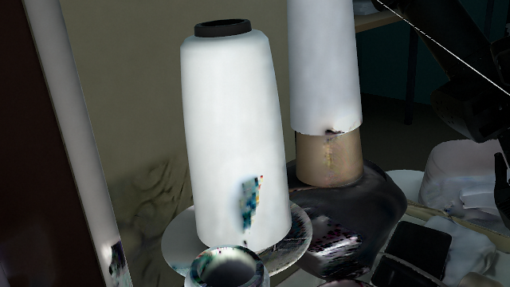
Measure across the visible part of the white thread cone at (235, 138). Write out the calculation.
Real size ~ 6.9 cm
Edge pixels: (186, 144), (282, 134)
Size in the image = sqrt((282 - 186)**2 + (144 - 134)**2) = 97 px
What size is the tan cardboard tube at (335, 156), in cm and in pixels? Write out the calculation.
Real size ~ 6.5 cm
Edge pixels: (296, 160), (362, 155)
Size in the image = sqrt((362 - 296)**2 + (160 - 155)**2) = 66 px
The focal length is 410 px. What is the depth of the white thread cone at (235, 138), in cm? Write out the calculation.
Depth = focal length * real size / size in the image = 410 * 6.9 / 97 = 29.2 cm
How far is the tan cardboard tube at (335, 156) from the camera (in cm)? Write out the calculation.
Depth = focal length * real size / size in the image = 410 * 6.5 / 66 = 40.4 cm
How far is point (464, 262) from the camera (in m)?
0.483
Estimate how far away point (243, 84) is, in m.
0.262
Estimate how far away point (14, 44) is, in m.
0.474
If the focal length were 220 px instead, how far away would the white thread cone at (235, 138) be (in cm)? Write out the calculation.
Depth = focal length * real size / size in the image = 220 * 6.9 / 97 = 15.6 cm
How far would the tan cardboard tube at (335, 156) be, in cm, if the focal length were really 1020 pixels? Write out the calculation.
Depth = focal length * real size / size in the image = 1020 * 6.5 / 66 = 100.5 cm
